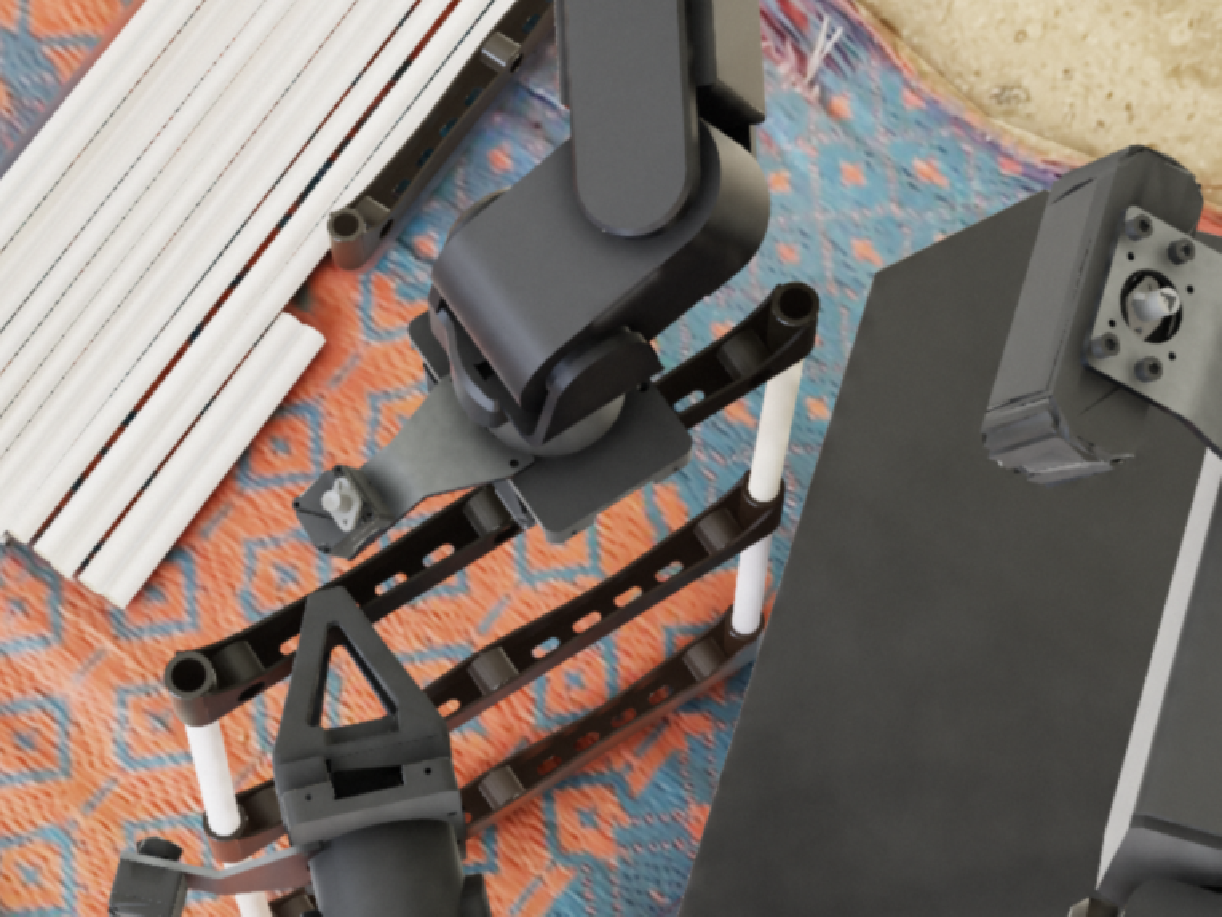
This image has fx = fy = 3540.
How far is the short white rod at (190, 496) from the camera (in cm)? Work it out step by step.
Actual span ≈ 17.8 cm
Edge pixels: (111, 602), (316, 330)
Apparent span = √((316 - 111)² + (602 - 330)²) = 341 px
Depth = focal length · actual span / apparent span = 3540 · 17.8 / 341 = 184.8 cm
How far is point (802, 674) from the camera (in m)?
1.52
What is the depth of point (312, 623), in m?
1.37
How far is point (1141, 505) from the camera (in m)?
1.54
